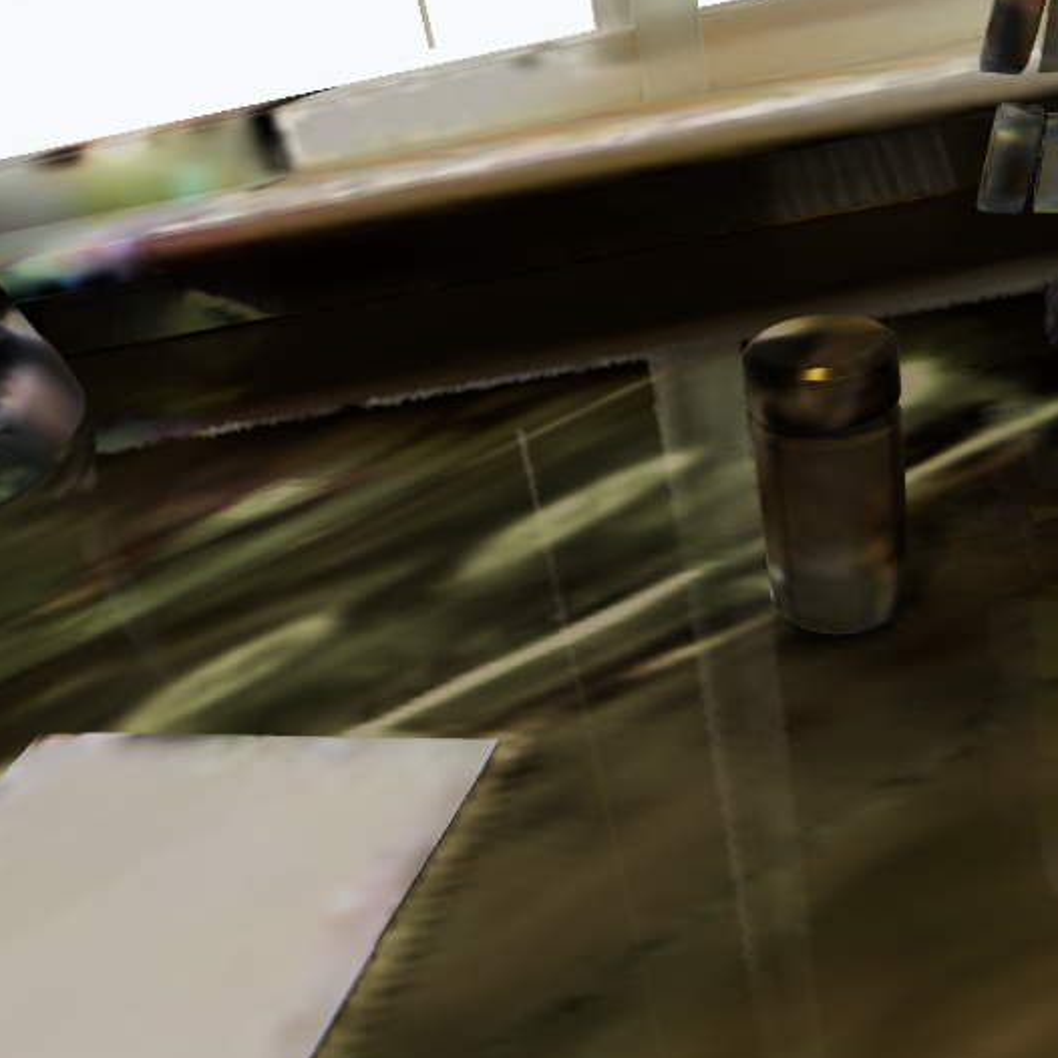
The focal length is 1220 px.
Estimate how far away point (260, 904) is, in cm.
33.8
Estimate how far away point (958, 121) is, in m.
0.696
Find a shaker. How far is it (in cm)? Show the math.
Pixel: (815, 443)
Endpoints: (817, 315), (840, 633)
Span in the image = √((840 − 817)² + (633 − 315)²) = 319 px
Actual span ≈ 9.9 cm
Depth = focal length × actual span ÷ span in the image = 1220 × 9.9 ÷ 319 = 37.9 cm
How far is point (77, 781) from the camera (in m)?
0.404
